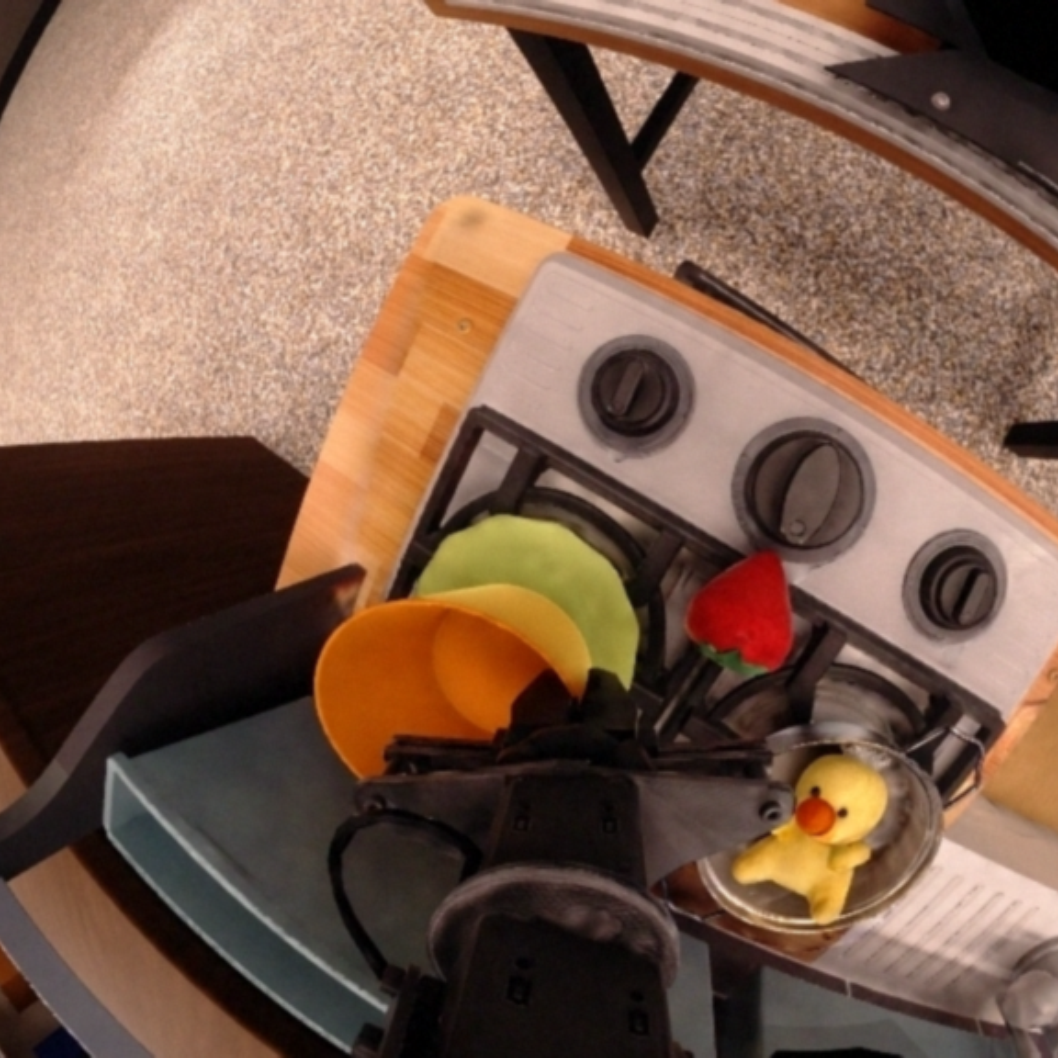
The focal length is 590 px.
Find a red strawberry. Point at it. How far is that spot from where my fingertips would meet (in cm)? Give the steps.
Where the fingertips would meet: at (582, 702), depth ~ 18.1 cm
Red strawberry: at (748, 636), depth ~ 19.0 cm
Ahead = object depth - fingertip depth = 19.0 - 18.1 = 0.9 cm
Right of the fingertips ~ 5.5 cm
Down from the fingertips ~ -1.9 cm
Distance = sqrt(ahead**2 + right**2 + down**2) = sqrt(0.9**2 + 5.5**2 + (-1.9)**2) = 5.9 cm
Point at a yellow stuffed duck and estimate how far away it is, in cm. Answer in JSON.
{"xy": [823, 810], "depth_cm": 18.6}
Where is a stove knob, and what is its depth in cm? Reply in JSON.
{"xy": [967, 594], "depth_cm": 19.6}
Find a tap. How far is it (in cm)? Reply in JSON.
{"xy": [1027, 1005], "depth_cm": 18.8}
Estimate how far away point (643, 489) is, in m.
0.240
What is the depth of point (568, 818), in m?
0.100
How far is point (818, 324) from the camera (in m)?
0.707
